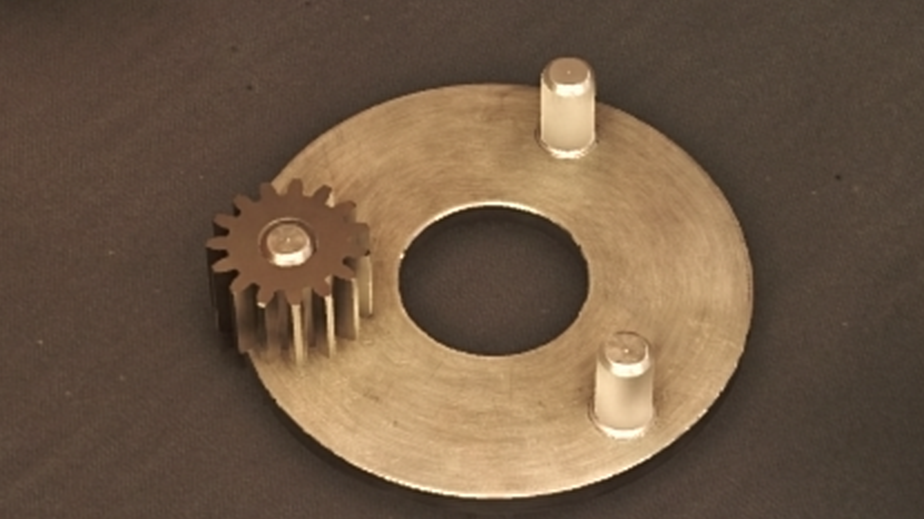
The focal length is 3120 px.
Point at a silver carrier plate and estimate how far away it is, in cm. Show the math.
Position in the image: (524, 410)
Edge pixels: (244, 360), (743, 237)
Size in pixels = sqrt((743 - 244)**2 + (360 - 237)**2) = 514 px
Actual size ~ 13.7 cm
Depth = focal length * actual size / size in pixels = 3120 * 13.7 / 514 = 83.2 cm
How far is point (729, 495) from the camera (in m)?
0.786
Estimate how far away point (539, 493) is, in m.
0.778
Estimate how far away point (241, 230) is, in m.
0.807
